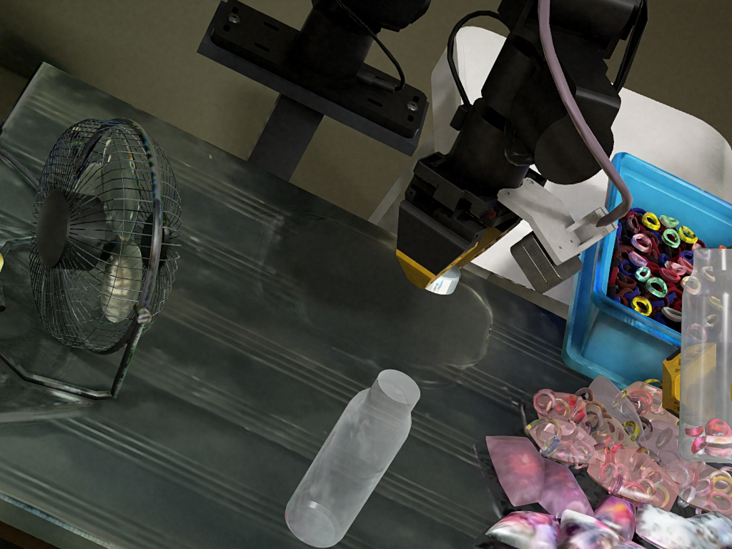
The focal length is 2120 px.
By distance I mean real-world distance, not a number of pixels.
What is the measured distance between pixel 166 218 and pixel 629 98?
80.9cm

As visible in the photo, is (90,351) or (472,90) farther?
(472,90)

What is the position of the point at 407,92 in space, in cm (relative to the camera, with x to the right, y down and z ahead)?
(3.8, -16.4, 190.4)

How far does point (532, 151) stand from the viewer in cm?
143.0

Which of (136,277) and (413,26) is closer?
(136,277)

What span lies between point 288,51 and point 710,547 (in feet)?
1.89

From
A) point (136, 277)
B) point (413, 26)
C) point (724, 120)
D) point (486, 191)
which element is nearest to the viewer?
point (136, 277)

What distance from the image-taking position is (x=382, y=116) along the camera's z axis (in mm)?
1857

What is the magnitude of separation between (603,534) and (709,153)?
68.6cm

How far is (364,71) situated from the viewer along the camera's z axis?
1899mm

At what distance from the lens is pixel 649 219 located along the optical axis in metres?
1.89

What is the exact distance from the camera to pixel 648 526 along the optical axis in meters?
1.60

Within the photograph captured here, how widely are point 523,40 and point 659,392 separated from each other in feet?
1.25

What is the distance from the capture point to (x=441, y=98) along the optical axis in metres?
2.07

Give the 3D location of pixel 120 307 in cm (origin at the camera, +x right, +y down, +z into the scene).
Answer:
(-16.8, 2.3, 144.7)

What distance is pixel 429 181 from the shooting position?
1.51 metres

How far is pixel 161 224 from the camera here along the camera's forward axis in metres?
1.41
